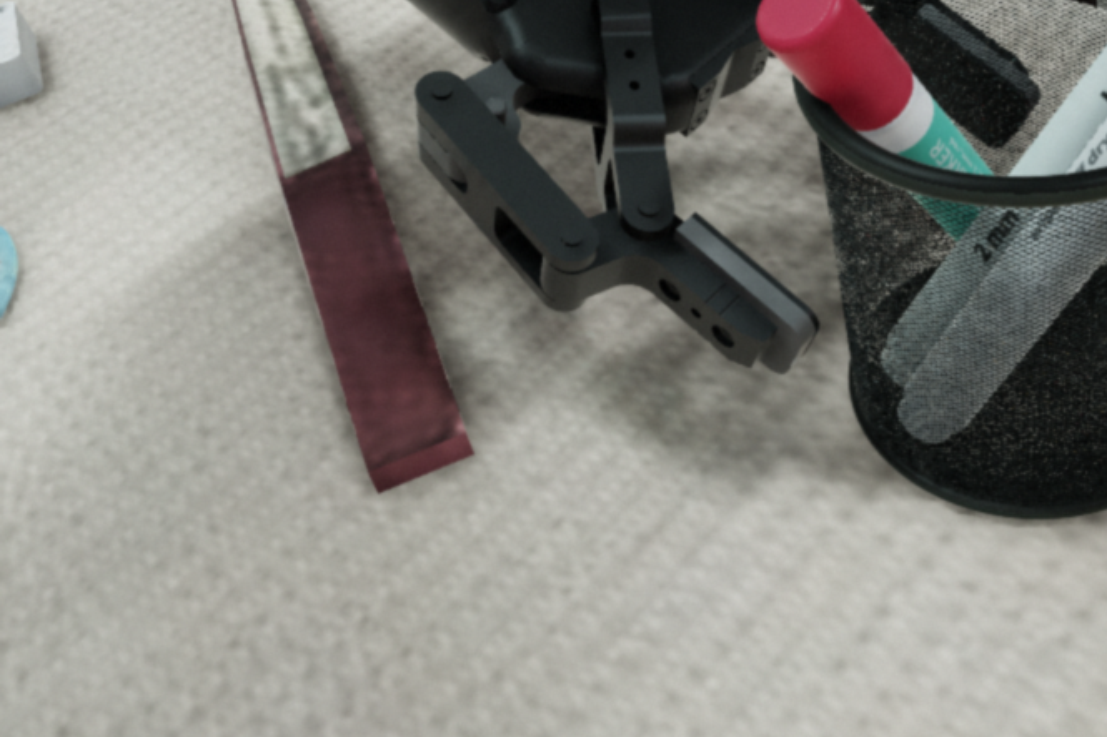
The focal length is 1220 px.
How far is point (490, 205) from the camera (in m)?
0.28
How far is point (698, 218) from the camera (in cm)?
27.2
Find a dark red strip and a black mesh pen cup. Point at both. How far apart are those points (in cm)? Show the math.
Dark red strip: pixel (327, 198), depth ≈ 39.5 cm
Black mesh pen cup: pixel (1054, 481), depth ≈ 27.8 cm
Gap in the image plane ≈ 20.8 cm
Depth gap = 39.5 − 27.8 = 11.7 cm
Distance = √(gap in the image plane² + depth gap²) = √(20.8² + 11.7²) = 23.9 cm
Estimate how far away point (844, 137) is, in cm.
22.5
